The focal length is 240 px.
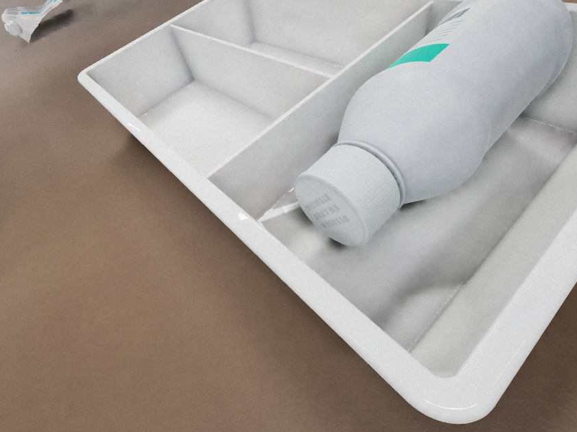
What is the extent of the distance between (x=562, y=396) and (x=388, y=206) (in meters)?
0.069

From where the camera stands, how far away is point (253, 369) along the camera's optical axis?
0.081m

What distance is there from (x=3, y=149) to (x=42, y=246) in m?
0.151

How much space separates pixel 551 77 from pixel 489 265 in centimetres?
7.2

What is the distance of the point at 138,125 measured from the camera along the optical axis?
0.338 ft

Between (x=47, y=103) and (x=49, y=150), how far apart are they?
3.64 inches

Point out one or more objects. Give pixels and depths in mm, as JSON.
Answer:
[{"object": "white bottle", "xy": [443, 145], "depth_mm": 72}]

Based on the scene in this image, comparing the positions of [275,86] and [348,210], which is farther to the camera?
[275,86]

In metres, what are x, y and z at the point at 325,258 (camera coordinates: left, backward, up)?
(-0.014, -0.098, -0.017)

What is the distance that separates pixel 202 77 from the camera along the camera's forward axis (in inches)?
7.28

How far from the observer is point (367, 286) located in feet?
0.294

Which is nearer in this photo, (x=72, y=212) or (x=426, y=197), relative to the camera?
(x=426, y=197)

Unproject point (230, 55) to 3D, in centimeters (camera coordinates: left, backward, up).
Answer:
(3.3, -14.0, 8.9)

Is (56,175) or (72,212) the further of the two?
(56,175)

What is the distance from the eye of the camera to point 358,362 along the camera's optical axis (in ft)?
0.260

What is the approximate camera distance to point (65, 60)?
0.964 feet

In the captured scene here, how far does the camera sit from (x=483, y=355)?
4.4cm

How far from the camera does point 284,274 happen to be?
0.057m
